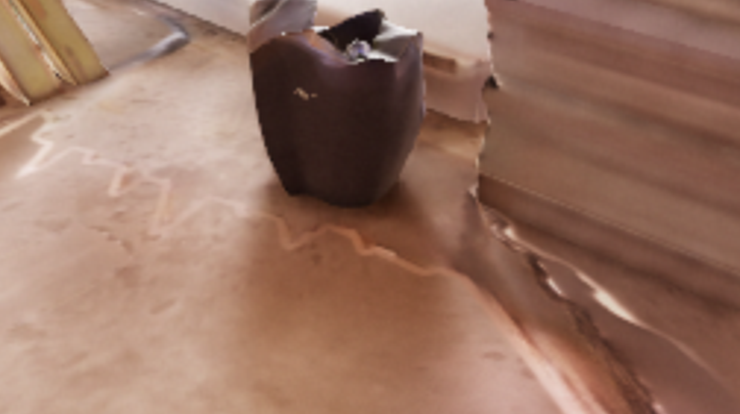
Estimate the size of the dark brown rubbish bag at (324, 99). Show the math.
Actual span ≈ 14.4 cm
Endpoints: (256, 99), (422, 99)
Span in the image = 422 - 256 = 166 px
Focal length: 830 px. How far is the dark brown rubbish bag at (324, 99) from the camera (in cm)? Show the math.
Distance = focal length * actual span / span in the image = 830 * 14.4 / 166 = 72.0 cm
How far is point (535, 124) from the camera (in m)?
0.695
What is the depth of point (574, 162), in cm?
69.0
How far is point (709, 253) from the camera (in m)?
0.647
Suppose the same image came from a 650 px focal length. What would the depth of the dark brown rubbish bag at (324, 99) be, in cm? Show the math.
Distance = focal length * actual span / span in the image = 650 * 14.4 / 166 = 56.4 cm
